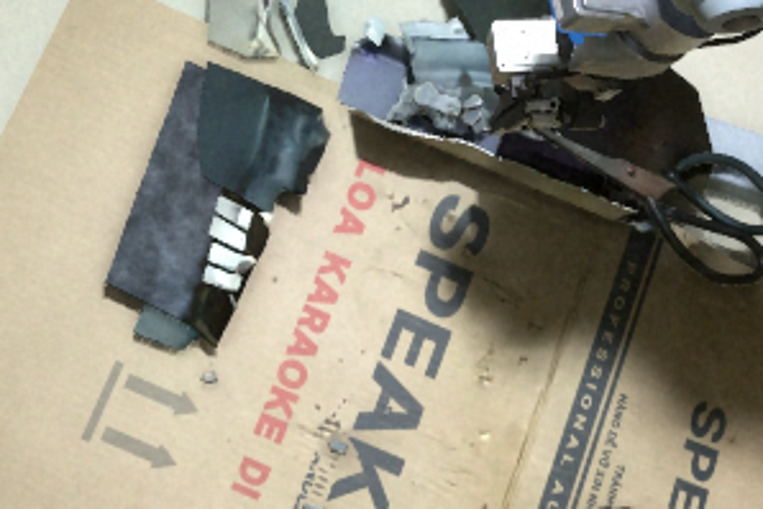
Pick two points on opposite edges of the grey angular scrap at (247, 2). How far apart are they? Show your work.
True size ≈ 5.2 cm
Edge pixels: (209, 2), (270, 2)
Apparent size = 270 - 209 = 61 px
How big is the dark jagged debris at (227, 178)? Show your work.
True size ≈ 22.9 cm
Edge pixels: (165, 345), (263, 84)
Apparent size = sqrt((263 - 165)^2 + (345 - 84)^2) = 279 px
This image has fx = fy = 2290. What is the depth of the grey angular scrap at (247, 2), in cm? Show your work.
Distance from the camera = focal length * true size / apparent size = 2290 * 5.2 / 61 = 195.2 cm
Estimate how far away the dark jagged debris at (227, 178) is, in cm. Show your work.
Distance from the camera = focal length * true size / apparent size = 2290 * 22.9 / 279 = 188.0 cm
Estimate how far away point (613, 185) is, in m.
1.860
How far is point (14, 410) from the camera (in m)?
1.694
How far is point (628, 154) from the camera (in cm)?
188.6
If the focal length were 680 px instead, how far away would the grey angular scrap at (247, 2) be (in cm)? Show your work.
Distance from the camera = focal length * true size / apparent size = 680 * 5.2 / 61 = 58.0 cm
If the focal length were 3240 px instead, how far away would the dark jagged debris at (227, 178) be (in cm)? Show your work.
Distance from the camera = focal length * true size / apparent size = 3240 * 22.9 / 279 = 265.9 cm
